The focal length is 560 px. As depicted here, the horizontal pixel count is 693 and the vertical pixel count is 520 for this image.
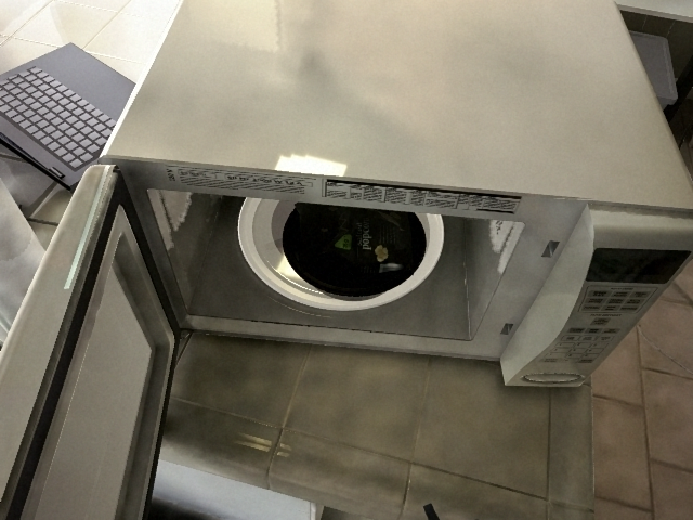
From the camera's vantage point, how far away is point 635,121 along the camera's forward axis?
53.7cm

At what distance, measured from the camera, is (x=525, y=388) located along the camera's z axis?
0.70 meters

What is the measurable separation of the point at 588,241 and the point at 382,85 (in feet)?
0.80

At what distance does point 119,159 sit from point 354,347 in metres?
0.36

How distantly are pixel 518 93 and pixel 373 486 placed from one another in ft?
1.45

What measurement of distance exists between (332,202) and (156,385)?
0.29m

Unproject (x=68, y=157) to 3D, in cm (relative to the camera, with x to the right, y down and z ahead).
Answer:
(-43.8, -16.2, 88.0)

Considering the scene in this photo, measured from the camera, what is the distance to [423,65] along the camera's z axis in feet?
1.89

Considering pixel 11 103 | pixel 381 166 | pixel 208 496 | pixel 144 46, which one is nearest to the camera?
pixel 381 166

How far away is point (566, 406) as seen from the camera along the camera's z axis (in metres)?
0.69

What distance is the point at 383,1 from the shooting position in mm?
651

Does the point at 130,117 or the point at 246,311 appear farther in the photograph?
the point at 246,311

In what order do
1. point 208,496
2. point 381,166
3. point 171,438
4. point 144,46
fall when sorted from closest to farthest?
point 381,166 < point 171,438 < point 208,496 < point 144,46

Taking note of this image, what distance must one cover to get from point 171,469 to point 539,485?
0.48 m

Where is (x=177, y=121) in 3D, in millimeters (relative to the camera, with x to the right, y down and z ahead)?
(-153, -125, 504)

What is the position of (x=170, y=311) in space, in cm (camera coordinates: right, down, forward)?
(-20.3, 5.9, 64.3)

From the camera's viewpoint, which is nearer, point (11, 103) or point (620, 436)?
point (11, 103)

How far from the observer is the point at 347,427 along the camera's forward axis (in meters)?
0.66

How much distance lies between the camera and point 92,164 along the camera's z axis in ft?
2.87

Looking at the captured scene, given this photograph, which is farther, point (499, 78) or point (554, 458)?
point (554, 458)

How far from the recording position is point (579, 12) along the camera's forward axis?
65.9 cm

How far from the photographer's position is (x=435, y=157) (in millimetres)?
493

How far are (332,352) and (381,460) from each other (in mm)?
148
